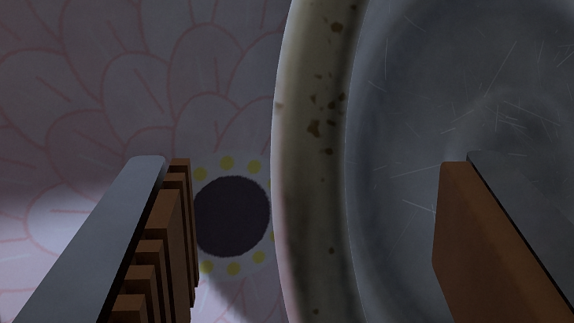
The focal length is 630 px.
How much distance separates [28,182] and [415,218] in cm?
9.4

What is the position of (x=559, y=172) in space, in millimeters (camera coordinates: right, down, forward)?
(78, 3, 182)

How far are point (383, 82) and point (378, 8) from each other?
2.0 centimetres

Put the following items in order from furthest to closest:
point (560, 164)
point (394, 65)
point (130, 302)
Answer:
point (560, 164) > point (394, 65) > point (130, 302)

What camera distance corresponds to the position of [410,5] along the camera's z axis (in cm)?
16.0

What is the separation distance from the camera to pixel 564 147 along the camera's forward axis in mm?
183

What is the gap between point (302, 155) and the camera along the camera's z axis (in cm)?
9.5

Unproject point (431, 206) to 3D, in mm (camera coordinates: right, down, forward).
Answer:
(38, 12, 166)

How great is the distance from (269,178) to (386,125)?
3.3 centimetres

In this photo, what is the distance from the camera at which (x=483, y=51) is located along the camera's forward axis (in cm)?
17.4

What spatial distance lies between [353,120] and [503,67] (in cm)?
5.2

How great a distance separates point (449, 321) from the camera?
0.17 m

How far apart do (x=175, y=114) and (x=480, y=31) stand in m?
0.09

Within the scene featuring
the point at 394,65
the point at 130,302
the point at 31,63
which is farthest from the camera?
the point at 394,65

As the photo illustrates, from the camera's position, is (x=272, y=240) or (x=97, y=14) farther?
(x=272, y=240)

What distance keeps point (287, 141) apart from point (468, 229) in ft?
0.12

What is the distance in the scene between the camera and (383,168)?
16.0 centimetres

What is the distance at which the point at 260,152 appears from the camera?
16.1 cm

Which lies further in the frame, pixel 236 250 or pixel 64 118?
pixel 236 250

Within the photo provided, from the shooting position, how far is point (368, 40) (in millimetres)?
151

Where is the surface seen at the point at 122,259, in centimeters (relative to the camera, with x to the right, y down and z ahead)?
(-1.4, 0.8, 5.3)

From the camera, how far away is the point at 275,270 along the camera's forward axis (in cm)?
17.0

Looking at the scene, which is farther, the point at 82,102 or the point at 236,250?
the point at 236,250
